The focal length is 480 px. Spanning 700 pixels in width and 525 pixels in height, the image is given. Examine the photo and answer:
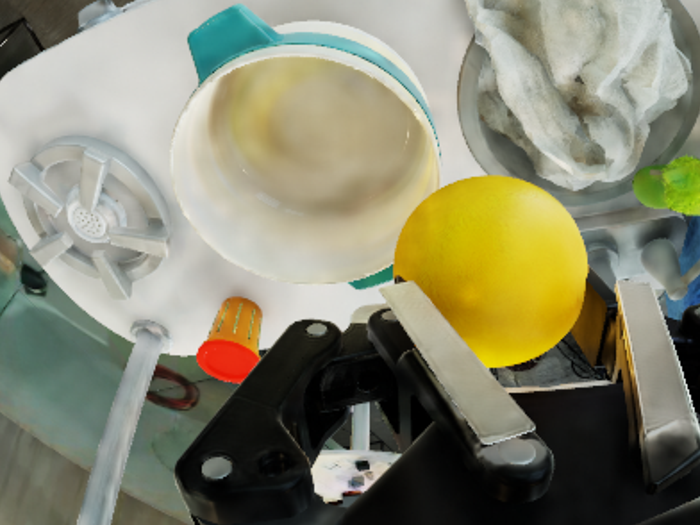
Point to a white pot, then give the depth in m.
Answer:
(274,199), 0.280 m

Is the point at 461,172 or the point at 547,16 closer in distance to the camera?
the point at 547,16

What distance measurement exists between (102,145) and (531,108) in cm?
27.0

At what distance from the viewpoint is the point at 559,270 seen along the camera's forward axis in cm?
12.5

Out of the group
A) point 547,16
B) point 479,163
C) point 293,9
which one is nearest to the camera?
point 547,16

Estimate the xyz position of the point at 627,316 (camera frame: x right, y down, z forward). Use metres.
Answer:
(0.060, 0.013, 0.092)

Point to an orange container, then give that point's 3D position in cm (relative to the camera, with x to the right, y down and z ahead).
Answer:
[240,329], at (-8.4, 5.1, 36.0)

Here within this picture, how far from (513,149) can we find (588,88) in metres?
0.089

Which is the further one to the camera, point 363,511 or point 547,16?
point 547,16

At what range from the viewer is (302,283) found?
0.808 feet

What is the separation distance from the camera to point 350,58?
169 millimetres

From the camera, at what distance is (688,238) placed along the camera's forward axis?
305mm

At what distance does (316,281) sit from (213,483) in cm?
17.8

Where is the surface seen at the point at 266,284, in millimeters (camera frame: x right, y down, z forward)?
(-65, 18, 375)

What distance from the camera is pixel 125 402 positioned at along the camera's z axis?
0.365 metres

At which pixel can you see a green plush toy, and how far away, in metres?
[672,179], 0.232 metres

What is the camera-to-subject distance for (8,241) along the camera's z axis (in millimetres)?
1453

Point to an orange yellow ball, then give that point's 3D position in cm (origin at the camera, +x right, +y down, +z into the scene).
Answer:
[484,240], at (3.6, -0.6, 12.6)

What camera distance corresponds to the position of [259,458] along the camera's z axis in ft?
0.248

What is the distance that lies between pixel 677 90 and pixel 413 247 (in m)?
0.196

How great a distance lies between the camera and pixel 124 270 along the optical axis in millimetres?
360
